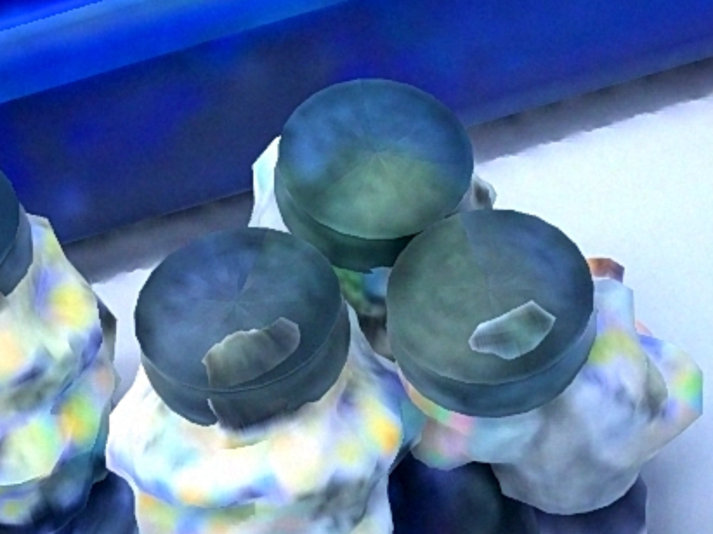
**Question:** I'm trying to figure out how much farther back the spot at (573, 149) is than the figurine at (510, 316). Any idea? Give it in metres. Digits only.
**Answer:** 0.102

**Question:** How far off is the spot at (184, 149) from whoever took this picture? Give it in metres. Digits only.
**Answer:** 0.326

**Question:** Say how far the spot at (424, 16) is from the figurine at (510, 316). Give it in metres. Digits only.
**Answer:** 0.095

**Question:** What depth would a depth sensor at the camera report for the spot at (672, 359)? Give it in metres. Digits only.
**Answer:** 0.257

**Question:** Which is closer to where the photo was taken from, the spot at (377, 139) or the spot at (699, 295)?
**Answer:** spot at (377, 139)

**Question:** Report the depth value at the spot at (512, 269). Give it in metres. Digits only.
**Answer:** 0.244

